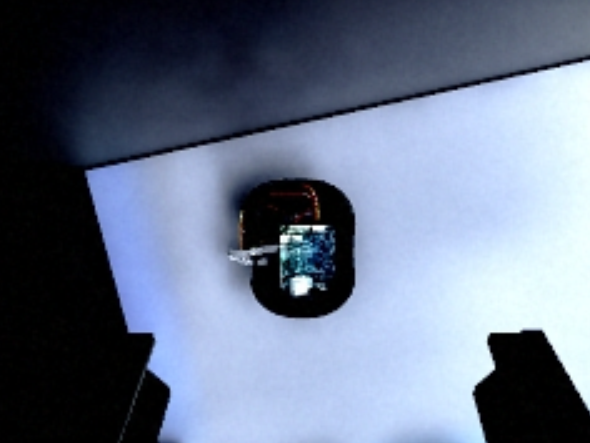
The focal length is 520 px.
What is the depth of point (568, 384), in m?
0.105
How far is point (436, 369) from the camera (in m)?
0.389
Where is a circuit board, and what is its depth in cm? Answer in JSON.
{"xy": [298, 256], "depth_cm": 34.7}
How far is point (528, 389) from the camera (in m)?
0.106
